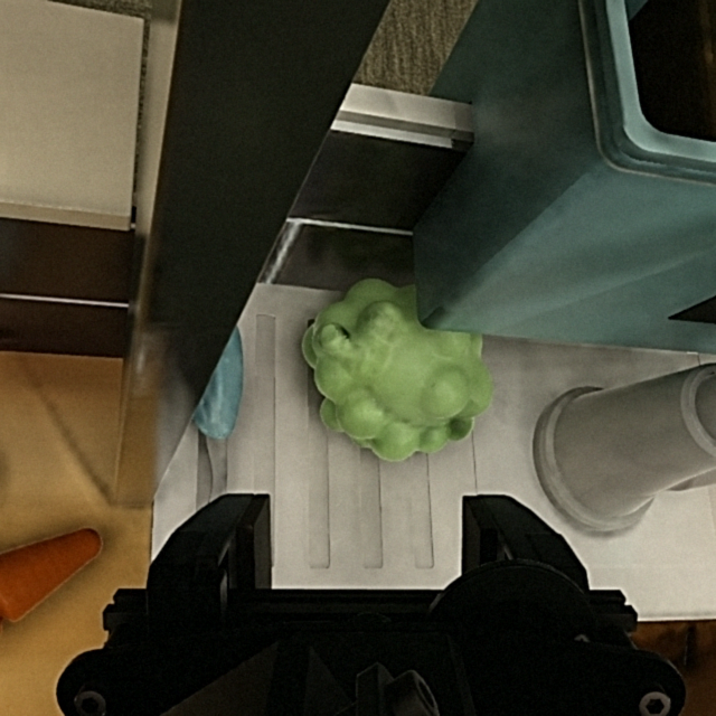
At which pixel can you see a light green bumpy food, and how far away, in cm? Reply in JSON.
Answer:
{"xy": [415, 402], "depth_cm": 22.8}

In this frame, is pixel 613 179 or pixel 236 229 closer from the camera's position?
pixel 236 229

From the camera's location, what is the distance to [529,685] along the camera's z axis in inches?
4.96

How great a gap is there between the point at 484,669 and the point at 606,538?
163 millimetres

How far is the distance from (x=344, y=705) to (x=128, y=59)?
0.412 ft

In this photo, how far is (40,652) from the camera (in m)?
0.210

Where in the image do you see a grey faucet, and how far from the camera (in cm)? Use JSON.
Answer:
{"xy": [661, 440], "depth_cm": 22.7}

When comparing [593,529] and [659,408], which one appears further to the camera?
[593,529]

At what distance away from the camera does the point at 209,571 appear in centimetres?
14.3

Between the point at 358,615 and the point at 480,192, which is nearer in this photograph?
the point at 358,615

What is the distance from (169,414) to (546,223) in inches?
3.21

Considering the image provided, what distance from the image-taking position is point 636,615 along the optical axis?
0.143m

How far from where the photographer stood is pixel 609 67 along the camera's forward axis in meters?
0.113

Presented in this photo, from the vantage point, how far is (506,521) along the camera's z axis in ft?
0.536

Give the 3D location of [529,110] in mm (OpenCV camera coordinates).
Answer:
(35, -51, 156)

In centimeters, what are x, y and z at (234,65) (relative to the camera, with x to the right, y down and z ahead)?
(-0.7, -1.8, 4.6)

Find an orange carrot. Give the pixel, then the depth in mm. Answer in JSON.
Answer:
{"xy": [41, 562], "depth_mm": 202}

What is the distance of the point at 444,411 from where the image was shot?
226 millimetres

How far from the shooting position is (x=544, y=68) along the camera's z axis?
15.1cm

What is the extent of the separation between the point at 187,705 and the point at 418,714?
2.6cm
